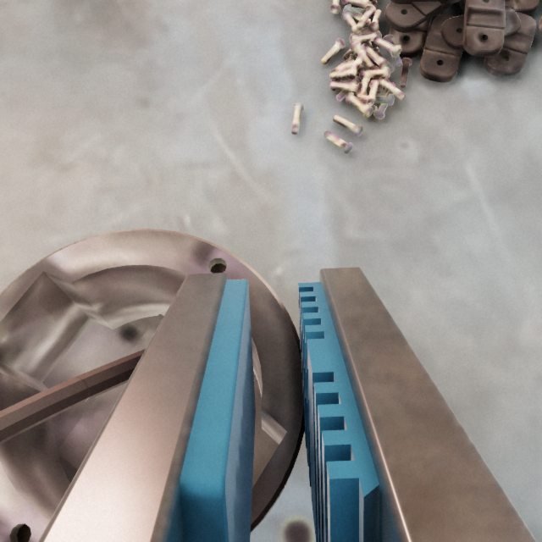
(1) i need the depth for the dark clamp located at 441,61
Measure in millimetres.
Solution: roughly 172 mm
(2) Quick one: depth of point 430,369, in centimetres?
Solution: roughly 14.3 cm
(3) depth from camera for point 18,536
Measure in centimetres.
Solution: roughly 7.7 cm
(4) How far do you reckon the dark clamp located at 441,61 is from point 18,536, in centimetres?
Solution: roughly 16.0 cm
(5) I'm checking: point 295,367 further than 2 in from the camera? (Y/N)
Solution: Y
